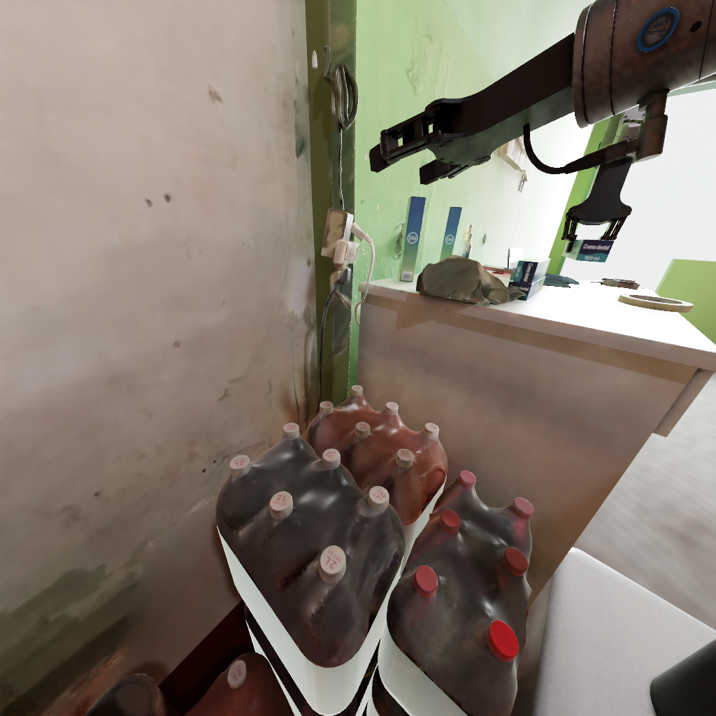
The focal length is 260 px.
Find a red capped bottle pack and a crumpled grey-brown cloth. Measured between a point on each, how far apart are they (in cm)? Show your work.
Red capped bottle pack: at (450, 581), depth ≈ 35.5 cm
Crumpled grey-brown cloth: at (463, 277), depth ≈ 45.8 cm
Gap across the image ≈ 45.2 cm
Depth gap = 45.8 - 35.5 = 10.3 cm
Straight-line distance = sqrt(gap across the image^2 + depth gap^2) = sqrt(45.2^2 + 10.3^2) = 46.4 cm
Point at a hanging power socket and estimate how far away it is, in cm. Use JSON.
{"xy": [340, 247], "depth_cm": 47.7}
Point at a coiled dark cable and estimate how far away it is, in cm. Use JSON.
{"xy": [345, 75], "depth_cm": 42.9}
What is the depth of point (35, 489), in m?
0.35
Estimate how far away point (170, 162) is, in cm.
36.0
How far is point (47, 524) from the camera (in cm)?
37.7
